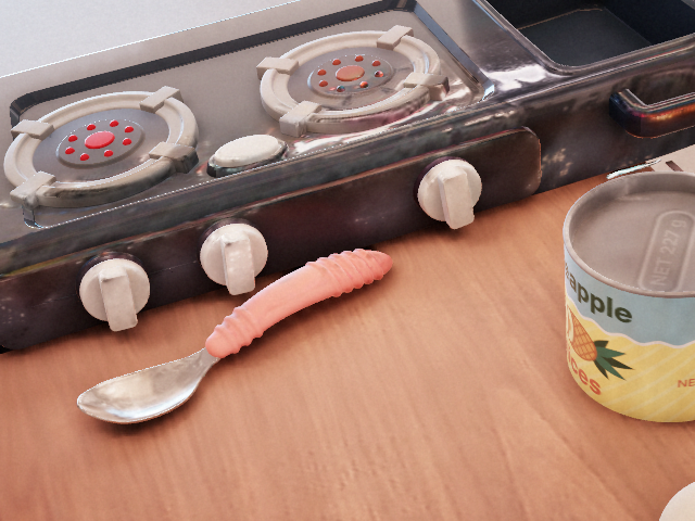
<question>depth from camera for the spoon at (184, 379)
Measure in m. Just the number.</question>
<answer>0.409</answer>
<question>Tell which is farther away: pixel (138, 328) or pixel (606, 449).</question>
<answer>pixel (138, 328)</answer>
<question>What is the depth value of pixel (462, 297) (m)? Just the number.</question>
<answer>0.428</answer>
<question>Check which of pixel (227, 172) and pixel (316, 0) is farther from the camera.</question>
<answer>pixel (316, 0)</answer>
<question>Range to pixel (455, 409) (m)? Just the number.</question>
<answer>0.382</answer>
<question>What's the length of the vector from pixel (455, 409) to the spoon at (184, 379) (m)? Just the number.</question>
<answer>0.102</answer>
